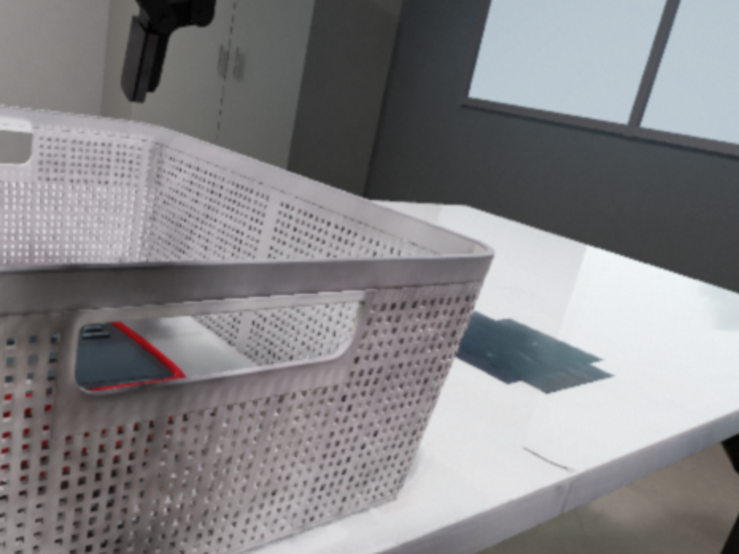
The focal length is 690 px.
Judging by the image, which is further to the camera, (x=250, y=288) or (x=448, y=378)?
(x=448, y=378)

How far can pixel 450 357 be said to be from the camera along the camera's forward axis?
12.45 inches

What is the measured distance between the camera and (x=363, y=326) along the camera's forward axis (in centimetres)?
26.1

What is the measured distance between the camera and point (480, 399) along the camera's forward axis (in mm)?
487

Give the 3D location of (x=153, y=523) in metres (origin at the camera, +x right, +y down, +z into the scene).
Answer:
(-0.075, 0.086, 0.231)

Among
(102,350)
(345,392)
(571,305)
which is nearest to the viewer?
(345,392)

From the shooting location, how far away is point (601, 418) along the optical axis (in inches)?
19.70

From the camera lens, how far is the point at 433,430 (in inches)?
16.62

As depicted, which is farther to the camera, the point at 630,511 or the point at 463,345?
the point at 630,511

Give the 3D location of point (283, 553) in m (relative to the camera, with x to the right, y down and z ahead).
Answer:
(-0.036, 0.116, 0.280)

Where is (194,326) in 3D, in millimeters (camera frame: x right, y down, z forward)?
(-128, 36, 494)

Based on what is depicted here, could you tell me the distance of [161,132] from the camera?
0.54 meters

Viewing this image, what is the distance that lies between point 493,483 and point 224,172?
27.2 cm

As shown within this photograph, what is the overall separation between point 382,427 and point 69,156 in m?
0.35

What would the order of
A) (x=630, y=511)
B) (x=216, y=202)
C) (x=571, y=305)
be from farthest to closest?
1. (x=630, y=511)
2. (x=571, y=305)
3. (x=216, y=202)

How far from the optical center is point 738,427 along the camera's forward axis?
601mm

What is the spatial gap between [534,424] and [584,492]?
5.5 cm

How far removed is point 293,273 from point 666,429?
38.5 cm

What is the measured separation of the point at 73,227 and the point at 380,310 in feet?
1.17

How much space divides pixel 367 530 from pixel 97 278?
18.9cm

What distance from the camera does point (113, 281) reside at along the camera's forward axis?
0.18 metres

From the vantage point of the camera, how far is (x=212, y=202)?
0.49 m
